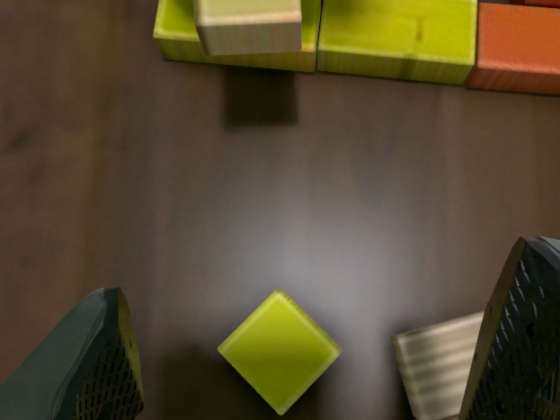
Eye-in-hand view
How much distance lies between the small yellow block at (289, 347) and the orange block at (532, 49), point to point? Straight line: 14.2 centimetres.
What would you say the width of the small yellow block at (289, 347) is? About 3.1 centimetres across.
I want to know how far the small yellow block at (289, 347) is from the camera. Maybe 15.2 centimetres.
